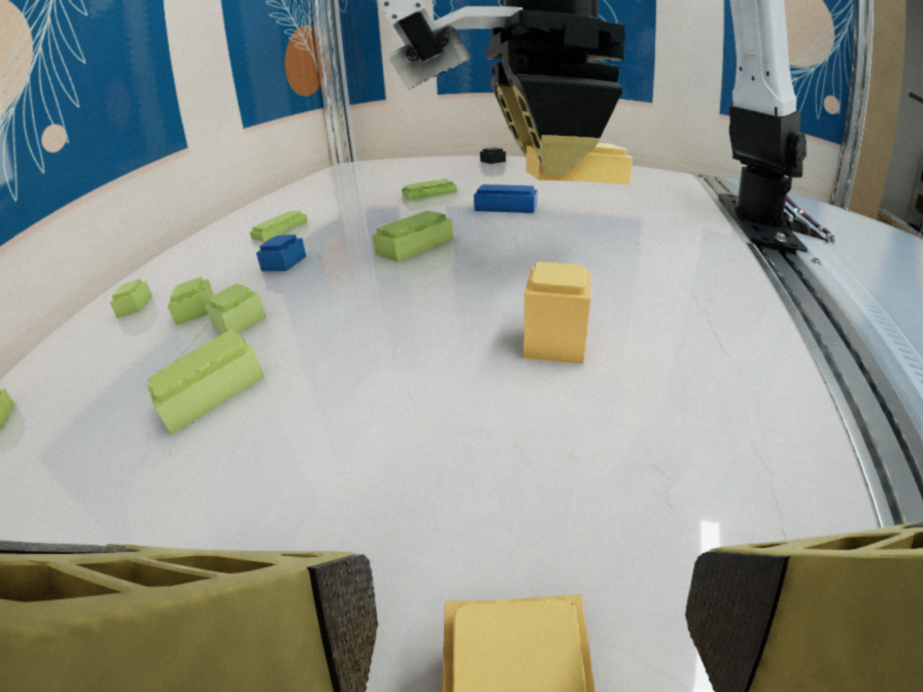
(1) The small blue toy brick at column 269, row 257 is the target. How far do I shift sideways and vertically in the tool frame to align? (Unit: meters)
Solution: To center the small blue toy brick at column 269, row 257 on the tool axis, the gripper moves 0.192m left and 0.129m up.
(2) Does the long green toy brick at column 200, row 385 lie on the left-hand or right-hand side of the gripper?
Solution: For the long green toy brick at column 200, row 385, it's left.
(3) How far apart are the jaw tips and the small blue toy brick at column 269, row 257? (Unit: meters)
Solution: It's 0.370m.
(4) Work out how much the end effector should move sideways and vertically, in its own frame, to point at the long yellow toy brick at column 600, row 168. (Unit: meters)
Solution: The in-plane displacement from the gripper axis to the long yellow toy brick at column 600, row 168 amounts to 0.069m right and 0.161m up.
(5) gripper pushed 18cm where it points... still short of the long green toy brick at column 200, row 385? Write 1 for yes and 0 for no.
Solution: 0
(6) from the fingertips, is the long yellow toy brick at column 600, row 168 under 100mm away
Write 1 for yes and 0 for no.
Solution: 0
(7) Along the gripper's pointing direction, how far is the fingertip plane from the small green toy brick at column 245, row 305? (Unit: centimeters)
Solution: Around 20.8cm to go.
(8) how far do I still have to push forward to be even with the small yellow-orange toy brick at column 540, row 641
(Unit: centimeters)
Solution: The small yellow-orange toy brick at column 540, row 641 is 1.2cm ahead.
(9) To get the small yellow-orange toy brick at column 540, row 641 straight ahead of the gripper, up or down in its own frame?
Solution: To aim directly at the small yellow-orange toy brick at column 540, row 641, the end effector must shift, in its own frame, down.
